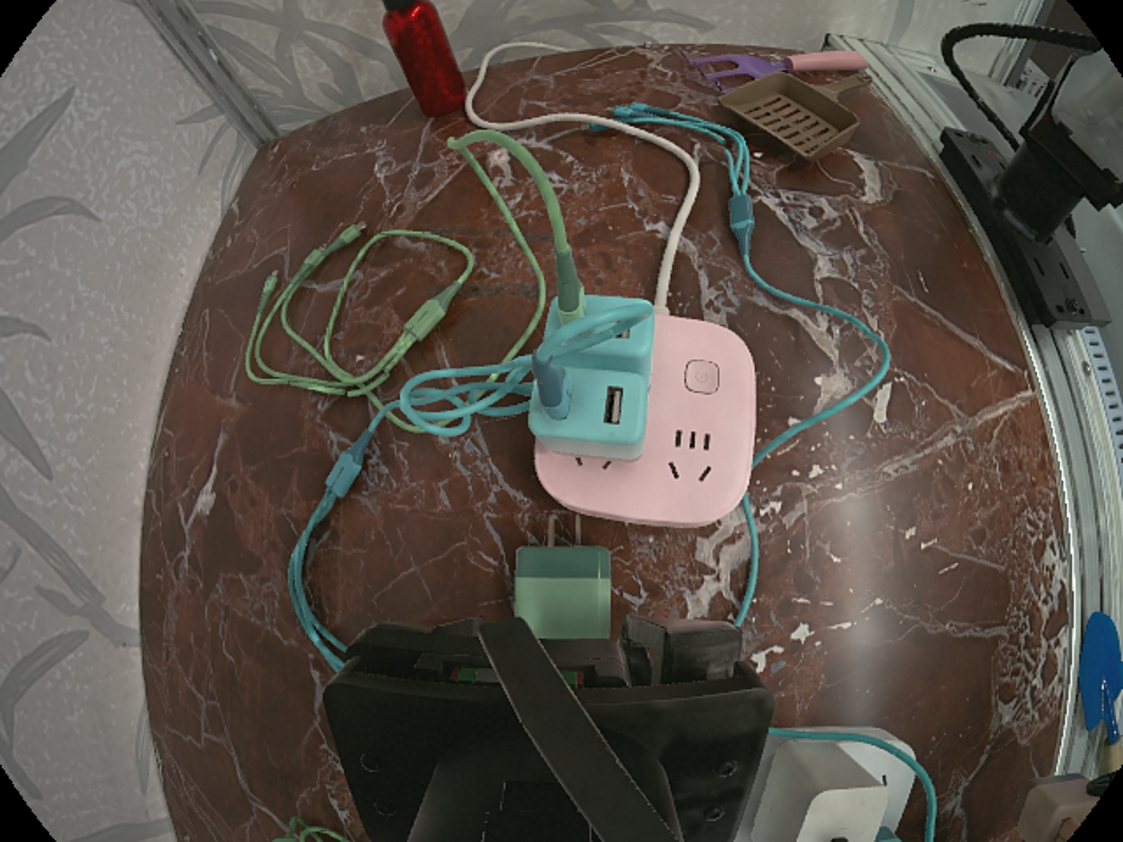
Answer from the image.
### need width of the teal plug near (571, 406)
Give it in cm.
4.0

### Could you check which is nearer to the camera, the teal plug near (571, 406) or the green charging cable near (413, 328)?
teal plug

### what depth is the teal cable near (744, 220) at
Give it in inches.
9.6

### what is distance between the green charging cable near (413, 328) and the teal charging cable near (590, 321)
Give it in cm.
17.6

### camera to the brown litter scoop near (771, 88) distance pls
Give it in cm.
28.8

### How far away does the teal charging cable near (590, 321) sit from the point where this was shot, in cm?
10.7

